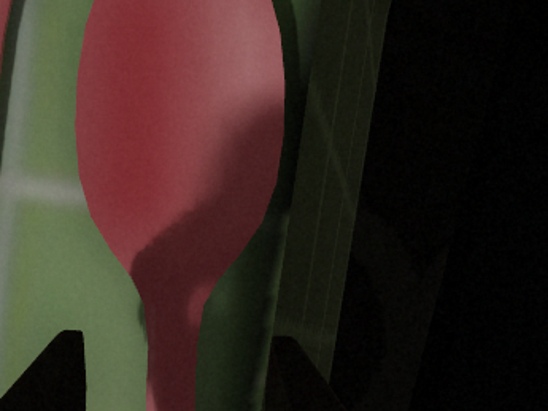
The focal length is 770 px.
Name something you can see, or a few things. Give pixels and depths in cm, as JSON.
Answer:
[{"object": "pink spoon", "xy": [173, 5], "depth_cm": 11.5}]

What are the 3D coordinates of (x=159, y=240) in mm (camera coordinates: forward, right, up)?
(123, -18, -6)

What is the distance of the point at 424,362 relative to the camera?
1.647 ft

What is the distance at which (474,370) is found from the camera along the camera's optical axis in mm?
431

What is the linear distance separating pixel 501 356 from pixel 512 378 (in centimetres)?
1.7

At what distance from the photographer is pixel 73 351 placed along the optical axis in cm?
9.8

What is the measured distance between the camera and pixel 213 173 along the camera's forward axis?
12.2 centimetres

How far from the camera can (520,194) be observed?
41.4 cm

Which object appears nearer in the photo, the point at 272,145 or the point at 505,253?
the point at 272,145

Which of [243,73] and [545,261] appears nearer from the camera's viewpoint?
[243,73]

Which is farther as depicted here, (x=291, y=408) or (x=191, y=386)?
(x=191, y=386)

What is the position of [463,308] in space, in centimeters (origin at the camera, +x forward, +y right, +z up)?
(45.9, 10.8, -5.9)

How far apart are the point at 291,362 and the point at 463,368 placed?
1.206 feet

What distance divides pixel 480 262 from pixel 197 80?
1.165ft

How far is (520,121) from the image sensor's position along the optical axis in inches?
16.86

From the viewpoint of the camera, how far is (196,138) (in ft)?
0.398

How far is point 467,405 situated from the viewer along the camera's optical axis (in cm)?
43.2

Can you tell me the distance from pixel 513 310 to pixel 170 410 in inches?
11.90
